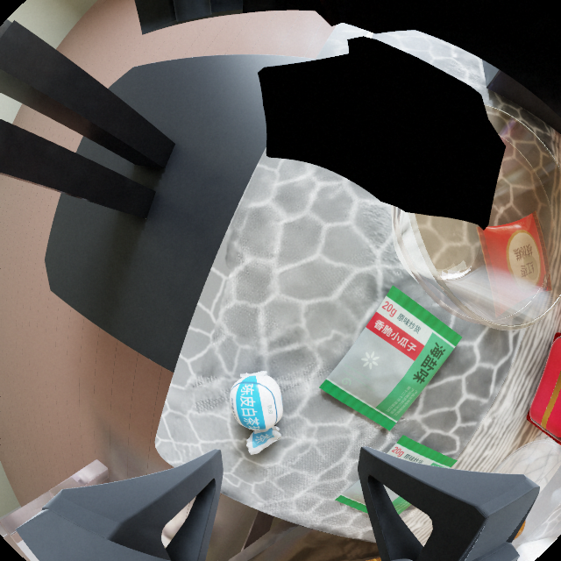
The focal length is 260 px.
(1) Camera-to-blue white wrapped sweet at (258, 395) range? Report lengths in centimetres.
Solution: 14.7 centimetres or so.
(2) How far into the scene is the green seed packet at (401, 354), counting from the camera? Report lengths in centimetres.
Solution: Maybe 15.3 centimetres.
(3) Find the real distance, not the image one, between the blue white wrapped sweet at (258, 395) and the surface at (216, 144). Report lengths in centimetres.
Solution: Best guess: 38.6 centimetres.
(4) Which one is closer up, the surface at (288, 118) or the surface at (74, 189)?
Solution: Looks like the surface at (288, 118).
